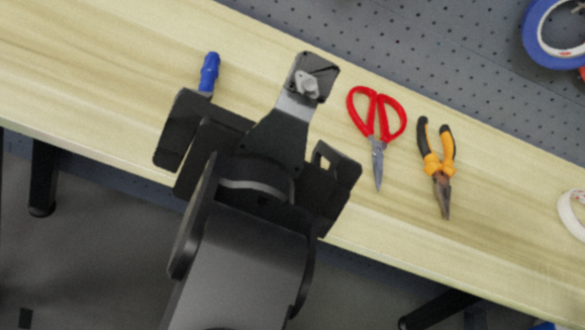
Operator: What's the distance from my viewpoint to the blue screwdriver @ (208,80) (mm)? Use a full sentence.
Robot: Seen from the camera, the blue screwdriver @ (208,80) lies at a depth of 580 millimeters.
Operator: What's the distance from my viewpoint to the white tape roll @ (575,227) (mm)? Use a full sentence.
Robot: Seen from the camera, the white tape roll @ (575,227) lies at a depth of 715 millimeters.
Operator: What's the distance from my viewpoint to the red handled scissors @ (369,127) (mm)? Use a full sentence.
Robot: Seen from the camera, the red handled scissors @ (369,127) lie at a depth of 657 millimeters.
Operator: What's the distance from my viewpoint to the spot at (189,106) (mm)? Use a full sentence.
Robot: Seen from the camera, the spot at (189,106) lies at a depth of 353 millimeters.
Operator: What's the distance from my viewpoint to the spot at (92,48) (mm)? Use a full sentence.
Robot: Seen from the camera, the spot at (92,48) lies at a depth of 561 millimeters.
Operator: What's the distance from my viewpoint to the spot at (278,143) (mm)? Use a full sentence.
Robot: Seen from the camera, the spot at (278,143) lies at a depth of 344 millimeters.
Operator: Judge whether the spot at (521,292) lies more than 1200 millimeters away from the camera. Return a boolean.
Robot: False
